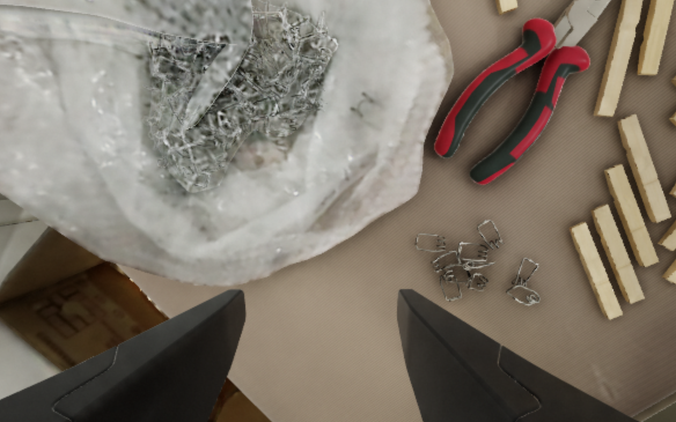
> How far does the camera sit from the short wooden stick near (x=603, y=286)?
~0.203 m
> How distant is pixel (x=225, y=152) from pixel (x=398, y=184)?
~0.122 m
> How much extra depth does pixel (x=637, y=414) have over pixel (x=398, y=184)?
~0.044 m
